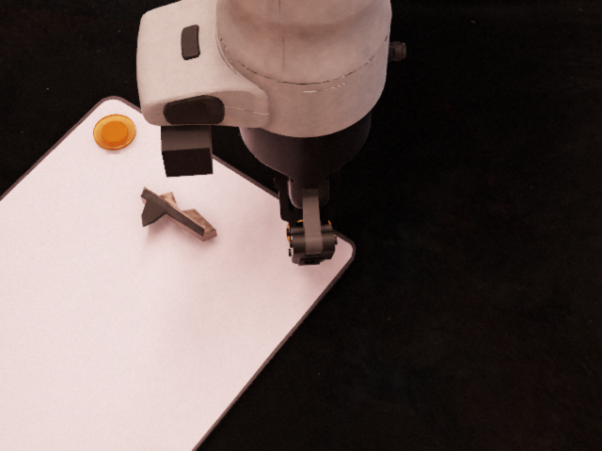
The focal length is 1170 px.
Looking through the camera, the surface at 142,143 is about 0.849 m away.
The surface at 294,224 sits 0.712 m from the camera.
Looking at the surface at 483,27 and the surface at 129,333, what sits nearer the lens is the surface at 129,333.
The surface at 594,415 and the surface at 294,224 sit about 0.226 m from each other.
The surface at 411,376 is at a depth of 0.755 m.
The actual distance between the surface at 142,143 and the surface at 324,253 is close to 0.230 m.
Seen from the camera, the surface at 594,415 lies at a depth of 0.739 m.
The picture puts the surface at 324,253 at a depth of 0.674 m.
